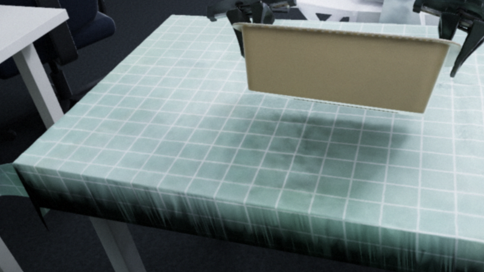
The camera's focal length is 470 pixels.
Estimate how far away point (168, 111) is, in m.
0.891
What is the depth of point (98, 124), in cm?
88.1
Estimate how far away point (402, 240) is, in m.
0.624
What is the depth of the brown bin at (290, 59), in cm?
61.9
